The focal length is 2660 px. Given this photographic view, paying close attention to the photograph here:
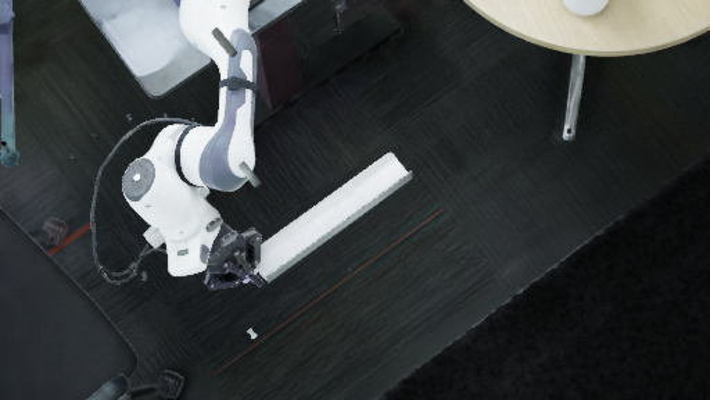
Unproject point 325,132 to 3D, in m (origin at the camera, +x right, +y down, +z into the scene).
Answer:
(-0.064, -0.144, 5.692)

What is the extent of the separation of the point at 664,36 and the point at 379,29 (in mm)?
870

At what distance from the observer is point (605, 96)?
5.70m

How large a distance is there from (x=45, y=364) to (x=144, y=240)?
1.906 feet

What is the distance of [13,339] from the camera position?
16.863 feet

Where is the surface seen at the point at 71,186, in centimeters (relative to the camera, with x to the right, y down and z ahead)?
(-60.5, -2.8, 567.0)

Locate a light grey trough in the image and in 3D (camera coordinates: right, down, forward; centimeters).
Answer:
(383, 179), at (4.8, -3.4, 452.2)

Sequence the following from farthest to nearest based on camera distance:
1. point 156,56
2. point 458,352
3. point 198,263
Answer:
point 458,352 > point 156,56 > point 198,263

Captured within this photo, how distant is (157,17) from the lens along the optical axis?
502.9cm

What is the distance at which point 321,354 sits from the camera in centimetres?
554.1

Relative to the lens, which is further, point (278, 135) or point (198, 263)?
point (278, 135)

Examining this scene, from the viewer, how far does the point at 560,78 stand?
5.72 metres

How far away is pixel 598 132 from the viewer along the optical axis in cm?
567.6

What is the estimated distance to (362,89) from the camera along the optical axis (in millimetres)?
5721

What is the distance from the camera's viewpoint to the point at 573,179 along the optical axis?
564.5cm

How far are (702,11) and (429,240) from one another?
0.89m

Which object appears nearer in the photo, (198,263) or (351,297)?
(198,263)

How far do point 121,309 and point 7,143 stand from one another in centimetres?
114.7
